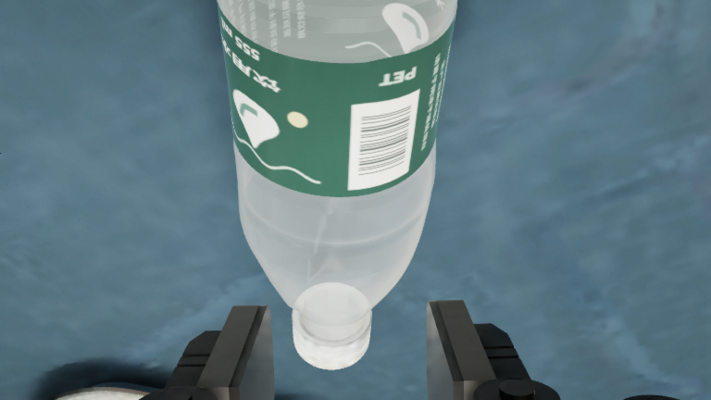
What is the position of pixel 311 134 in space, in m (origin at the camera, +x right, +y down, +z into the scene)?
(-0.012, -0.017, 0.209)

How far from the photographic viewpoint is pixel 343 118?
204 mm

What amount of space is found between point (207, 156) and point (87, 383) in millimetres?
173

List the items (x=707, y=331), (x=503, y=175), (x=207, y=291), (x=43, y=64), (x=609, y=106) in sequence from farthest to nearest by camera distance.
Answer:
(x=707, y=331) → (x=207, y=291) → (x=503, y=175) → (x=609, y=106) → (x=43, y=64)

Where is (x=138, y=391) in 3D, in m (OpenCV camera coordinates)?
(-0.104, 0.092, 0.382)

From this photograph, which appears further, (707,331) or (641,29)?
(707,331)

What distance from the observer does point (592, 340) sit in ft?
1.32

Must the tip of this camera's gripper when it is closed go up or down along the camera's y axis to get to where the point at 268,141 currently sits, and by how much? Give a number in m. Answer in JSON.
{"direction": "up", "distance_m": 0.047}

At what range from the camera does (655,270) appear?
36.5cm

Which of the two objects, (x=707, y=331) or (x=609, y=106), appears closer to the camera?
(x=609, y=106)

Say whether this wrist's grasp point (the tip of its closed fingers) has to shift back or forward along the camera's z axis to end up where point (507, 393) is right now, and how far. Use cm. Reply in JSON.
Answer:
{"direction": "back", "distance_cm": 4.2}

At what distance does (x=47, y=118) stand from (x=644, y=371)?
1.070ft

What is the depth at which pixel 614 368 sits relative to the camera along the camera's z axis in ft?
1.39

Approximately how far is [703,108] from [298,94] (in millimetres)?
172

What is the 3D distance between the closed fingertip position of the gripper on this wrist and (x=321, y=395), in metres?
0.28

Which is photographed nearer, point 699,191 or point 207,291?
point 699,191

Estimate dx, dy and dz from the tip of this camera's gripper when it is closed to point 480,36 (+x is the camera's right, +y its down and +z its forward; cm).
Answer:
(4.3, -8.6, 11.5)

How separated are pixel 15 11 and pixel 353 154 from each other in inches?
4.77

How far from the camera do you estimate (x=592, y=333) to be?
0.40 m

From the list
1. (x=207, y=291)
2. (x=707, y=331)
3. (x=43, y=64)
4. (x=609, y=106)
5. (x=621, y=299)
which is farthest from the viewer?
(x=707, y=331)

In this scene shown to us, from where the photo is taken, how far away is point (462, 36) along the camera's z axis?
0.873ft

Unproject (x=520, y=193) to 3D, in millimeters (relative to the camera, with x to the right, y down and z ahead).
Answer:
(67, -2, 323)

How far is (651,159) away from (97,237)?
22.4cm

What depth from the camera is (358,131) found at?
20.7 cm

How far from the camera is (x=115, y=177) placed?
30.3 centimetres

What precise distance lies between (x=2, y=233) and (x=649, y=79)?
0.26 m

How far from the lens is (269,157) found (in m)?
0.22
